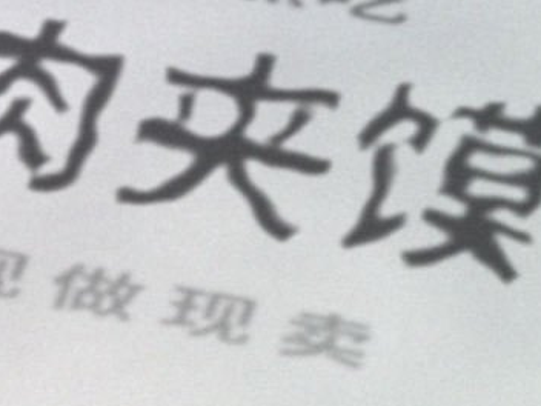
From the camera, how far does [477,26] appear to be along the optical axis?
513mm

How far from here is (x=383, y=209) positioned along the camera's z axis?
1.630 feet

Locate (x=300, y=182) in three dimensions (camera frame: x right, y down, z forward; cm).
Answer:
(0.4, -0.3, 50.1)

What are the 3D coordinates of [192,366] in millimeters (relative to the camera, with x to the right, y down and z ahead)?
(-9, 20, 486)

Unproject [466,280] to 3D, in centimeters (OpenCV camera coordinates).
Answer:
(2.4, 1.0, 48.9)

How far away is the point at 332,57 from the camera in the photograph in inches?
20.17

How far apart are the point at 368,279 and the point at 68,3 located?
0.201 ft

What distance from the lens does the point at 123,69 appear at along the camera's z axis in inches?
20.26

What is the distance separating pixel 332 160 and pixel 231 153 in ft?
0.043

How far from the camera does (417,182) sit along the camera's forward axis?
49.9cm

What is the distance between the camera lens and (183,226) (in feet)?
1.635

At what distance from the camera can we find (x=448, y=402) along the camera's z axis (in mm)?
479

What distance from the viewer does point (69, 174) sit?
0.505 m

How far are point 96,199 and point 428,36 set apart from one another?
0.049m

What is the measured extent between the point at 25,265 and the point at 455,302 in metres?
0.055

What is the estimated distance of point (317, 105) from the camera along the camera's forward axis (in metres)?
0.508
